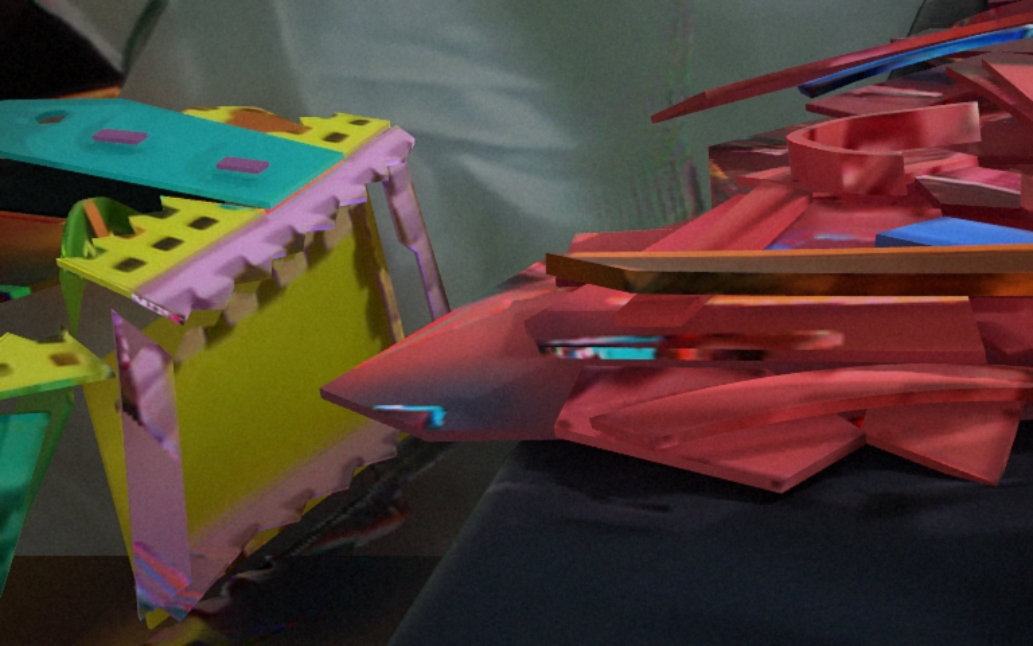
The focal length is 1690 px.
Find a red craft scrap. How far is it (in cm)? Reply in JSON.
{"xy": [986, 195], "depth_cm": 32.6}
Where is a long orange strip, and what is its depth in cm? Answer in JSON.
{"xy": [983, 269], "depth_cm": 27.7}
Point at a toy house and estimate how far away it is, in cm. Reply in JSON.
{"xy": [230, 382], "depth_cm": 75.2}
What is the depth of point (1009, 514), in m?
0.256
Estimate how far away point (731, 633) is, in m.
0.235
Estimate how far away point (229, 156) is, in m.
0.718
